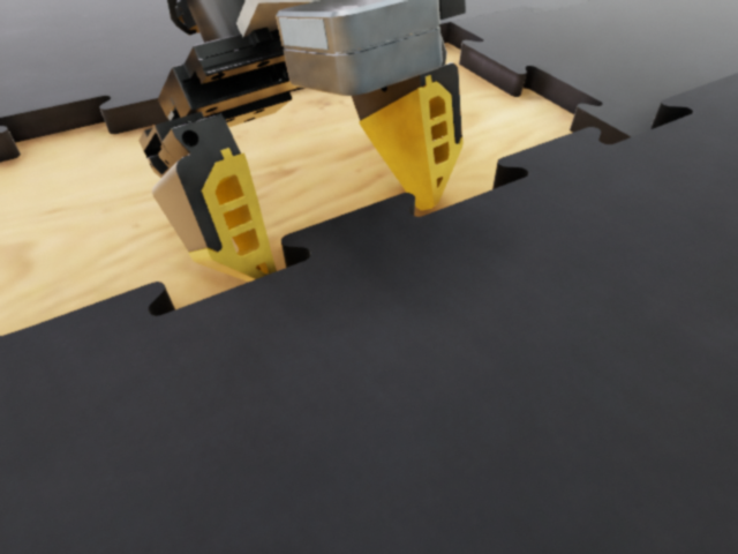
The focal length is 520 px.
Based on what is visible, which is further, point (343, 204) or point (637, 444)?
point (343, 204)

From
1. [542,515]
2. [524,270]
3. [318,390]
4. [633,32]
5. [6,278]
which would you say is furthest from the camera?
[633,32]

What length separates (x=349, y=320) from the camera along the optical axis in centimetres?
19.7

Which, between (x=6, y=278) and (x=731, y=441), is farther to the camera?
(x=6, y=278)

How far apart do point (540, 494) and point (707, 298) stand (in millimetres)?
109

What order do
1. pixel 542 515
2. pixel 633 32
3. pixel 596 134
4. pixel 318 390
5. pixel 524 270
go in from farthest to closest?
1. pixel 633 32
2. pixel 596 134
3. pixel 524 270
4. pixel 318 390
5. pixel 542 515

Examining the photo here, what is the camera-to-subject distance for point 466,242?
0.225m

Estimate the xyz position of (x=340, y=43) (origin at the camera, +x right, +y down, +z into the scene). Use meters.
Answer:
(-0.008, -0.067, 0.150)

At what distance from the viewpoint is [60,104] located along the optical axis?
321mm

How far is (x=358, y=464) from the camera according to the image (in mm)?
159

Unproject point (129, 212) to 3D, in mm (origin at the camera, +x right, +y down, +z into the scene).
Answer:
(-126, -34, 275)

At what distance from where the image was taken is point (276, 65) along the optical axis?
23.0 cm

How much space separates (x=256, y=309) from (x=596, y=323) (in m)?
0.128

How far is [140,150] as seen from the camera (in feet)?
1.043

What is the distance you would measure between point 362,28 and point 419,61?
0.024m

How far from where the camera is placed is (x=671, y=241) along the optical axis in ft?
0.732

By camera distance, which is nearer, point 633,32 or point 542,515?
point 542,515

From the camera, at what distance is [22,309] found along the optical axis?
0.227m

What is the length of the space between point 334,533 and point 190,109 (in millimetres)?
165

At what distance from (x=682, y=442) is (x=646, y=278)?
0.232 feet

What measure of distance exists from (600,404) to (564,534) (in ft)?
0.149

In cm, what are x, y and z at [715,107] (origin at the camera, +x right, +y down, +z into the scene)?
(19.8, -9.6, 29.8)

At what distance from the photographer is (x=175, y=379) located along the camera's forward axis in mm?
181
